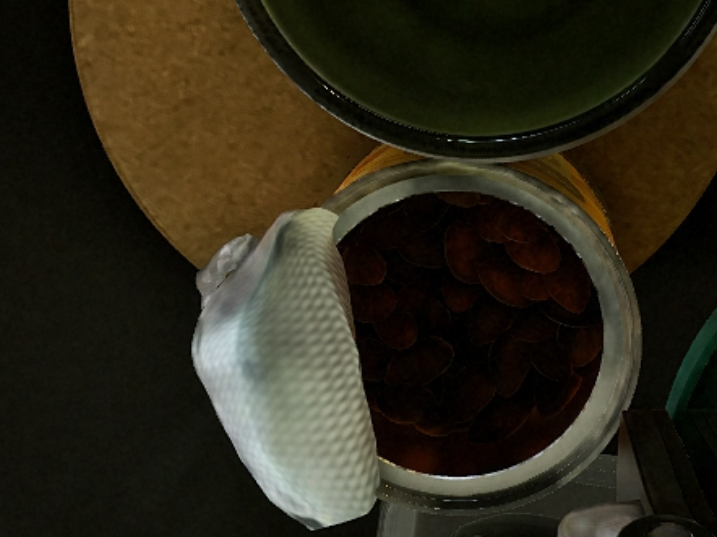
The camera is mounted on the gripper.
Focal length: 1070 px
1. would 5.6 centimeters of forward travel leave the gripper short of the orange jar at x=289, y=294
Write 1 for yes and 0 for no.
1
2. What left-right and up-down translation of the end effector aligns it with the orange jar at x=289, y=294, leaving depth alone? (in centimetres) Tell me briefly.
Go 6.9 centimeters left and 0.7 centimeters up.
